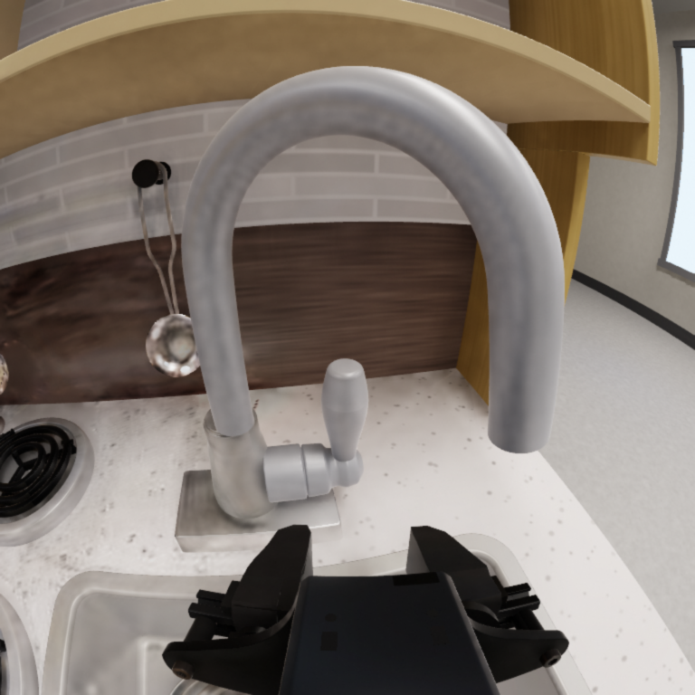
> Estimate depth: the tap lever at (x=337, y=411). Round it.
approx. 6 in
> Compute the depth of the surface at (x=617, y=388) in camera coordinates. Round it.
approx. 52 in
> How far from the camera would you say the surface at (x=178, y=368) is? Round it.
approx. 9 in
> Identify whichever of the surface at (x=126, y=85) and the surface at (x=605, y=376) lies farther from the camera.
the surface at (x=605, y=376)
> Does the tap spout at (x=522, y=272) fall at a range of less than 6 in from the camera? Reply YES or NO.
YES
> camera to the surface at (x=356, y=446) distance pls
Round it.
approx. 7 in
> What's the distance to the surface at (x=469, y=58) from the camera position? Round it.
approx. 4 in
